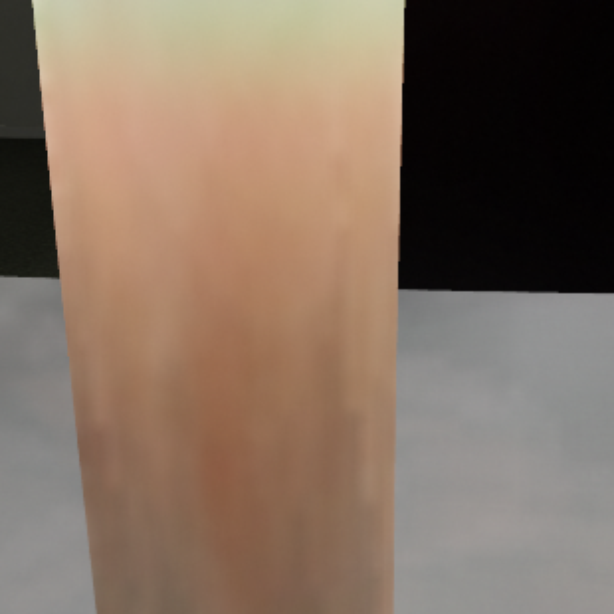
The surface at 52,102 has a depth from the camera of 3 inches.
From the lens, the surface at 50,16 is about 3 inches away.
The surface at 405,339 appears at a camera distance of 15 inches.
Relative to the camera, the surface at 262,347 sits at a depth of 3 inches.
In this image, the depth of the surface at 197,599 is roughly 3 inches.
